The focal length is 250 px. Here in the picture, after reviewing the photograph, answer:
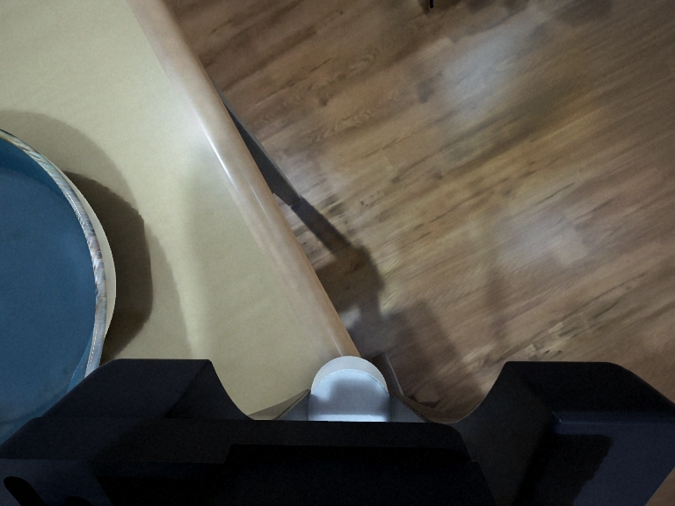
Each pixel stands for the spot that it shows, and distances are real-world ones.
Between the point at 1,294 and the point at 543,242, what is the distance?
1.19 metres

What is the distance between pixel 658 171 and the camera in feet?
2.89

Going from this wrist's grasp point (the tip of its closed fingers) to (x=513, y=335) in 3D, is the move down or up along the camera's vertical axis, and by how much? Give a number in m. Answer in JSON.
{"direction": "down", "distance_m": 0.212}

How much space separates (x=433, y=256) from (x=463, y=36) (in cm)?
80.5

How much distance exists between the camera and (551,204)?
2.929 ft

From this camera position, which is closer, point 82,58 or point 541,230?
point 82,58

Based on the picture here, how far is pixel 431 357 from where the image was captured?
902 mm

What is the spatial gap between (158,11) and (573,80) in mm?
1290

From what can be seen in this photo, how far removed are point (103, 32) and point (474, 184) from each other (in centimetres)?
98.7

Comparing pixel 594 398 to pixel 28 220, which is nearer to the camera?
pixel 594 398

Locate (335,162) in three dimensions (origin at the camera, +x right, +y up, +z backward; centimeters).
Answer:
(-0.8, 33.1, -92.2)

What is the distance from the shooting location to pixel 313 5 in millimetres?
931

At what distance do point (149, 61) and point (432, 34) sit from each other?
111.6cm

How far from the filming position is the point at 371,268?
2.994 feet

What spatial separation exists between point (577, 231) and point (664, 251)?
0.983ft

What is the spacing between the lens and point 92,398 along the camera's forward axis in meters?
0.04

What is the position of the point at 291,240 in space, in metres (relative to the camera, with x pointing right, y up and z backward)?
(-0.030, 0.008, -0.162)

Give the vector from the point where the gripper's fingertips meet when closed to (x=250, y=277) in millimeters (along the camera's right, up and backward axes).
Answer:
(-59, 66, -13)

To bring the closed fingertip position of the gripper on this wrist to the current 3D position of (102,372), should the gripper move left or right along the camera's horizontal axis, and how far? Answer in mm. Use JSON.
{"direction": "left", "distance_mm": 45}

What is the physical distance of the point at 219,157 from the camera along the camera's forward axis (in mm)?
155

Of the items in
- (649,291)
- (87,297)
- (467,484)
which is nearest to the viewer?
(467,484)

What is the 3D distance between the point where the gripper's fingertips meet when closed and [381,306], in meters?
0.79

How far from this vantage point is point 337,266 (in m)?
0.92

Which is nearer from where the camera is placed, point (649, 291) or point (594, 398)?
point (594, 398)

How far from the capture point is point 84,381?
40 mm

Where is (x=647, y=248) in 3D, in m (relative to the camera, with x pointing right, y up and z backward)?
(1.086, 0.017, -0.879)

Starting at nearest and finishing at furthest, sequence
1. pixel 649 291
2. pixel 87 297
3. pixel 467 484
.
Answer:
1. pixel 467 484
2. pixel 87 297
3. pixel 649 291
